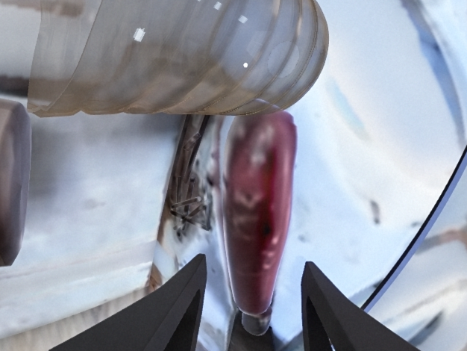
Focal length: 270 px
**Question:** How far does the arm still need to advance before the fingertips are even with the spot at [243, 180], in centimeters? Digits only.
**Answer:** 1.0

**Question:** Up or down in my own frame, to aim at the spot at [243, 180]?
**Answer:** up

**Question:** The gripper must shift which way to line up with the spot at [418, 10], left or right?
**Answer:** right

**Question:** tell me up or down in the wrist image to point at the spot at [418, 10]
**Answer:** up

**Question:** What lateral correction lines the TCP up with the spot at [243, 180], in centimeters? Digits only. Positive means left.
**Answer:** +0.4

**Question:** What's the distance to the spot at [418, 10] from the camera position, in centimeters? Digits only.
**Answer:** 8.0

